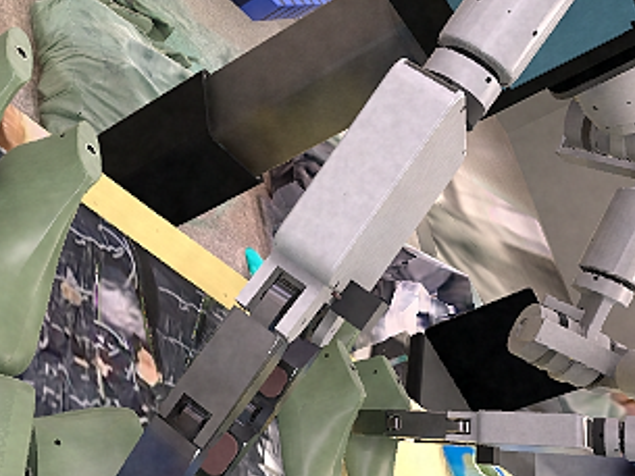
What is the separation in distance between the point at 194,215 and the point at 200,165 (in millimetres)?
113

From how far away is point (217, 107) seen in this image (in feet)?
3.894

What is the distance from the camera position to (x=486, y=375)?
7.701 feet

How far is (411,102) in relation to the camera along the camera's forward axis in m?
0.463

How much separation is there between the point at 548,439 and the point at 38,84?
1765 mm

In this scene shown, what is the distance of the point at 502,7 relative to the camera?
0.514 meters

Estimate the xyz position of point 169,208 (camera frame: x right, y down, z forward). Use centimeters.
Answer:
(-22.4, -4.4, 126.4)

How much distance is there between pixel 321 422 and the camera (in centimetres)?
97.6

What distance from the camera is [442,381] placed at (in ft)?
7.510

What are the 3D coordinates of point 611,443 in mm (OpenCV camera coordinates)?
(347, 248, 1052)

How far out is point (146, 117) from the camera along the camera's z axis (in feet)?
4.098

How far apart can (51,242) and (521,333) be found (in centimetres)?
84.9

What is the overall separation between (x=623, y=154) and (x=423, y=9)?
49.8 centimetres

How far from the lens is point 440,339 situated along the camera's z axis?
2322 mm

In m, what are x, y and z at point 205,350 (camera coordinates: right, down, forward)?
(-0.063, 0.063, 0.467)

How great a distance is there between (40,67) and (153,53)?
15.38 inches

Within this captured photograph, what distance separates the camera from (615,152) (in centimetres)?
137.7

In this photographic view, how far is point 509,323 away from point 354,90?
50.43 inches
